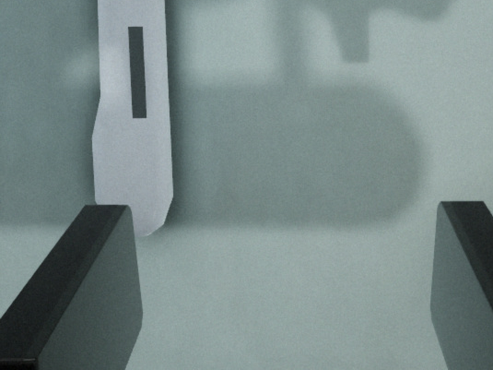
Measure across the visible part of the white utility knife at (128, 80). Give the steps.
True size ≈ 1.7 cm
Edges: (100, 82), (167, 79)
Size in pixels = √((167 − 100)² + (82 − 79)²) = 67 px
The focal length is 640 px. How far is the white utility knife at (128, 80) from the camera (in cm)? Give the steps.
Distance = focal length × true size ÷ size in pixels = 640 × 1.7 ÷ 67 = 16.2 cm
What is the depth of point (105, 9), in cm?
16.3
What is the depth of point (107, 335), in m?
0.09
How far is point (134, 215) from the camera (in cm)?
16.8
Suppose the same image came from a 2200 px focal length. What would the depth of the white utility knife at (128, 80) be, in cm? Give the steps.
Distance = focal length × true size ÷ size in pixels = 2200 × 1.7 ÷ 67 = 55.8 cm
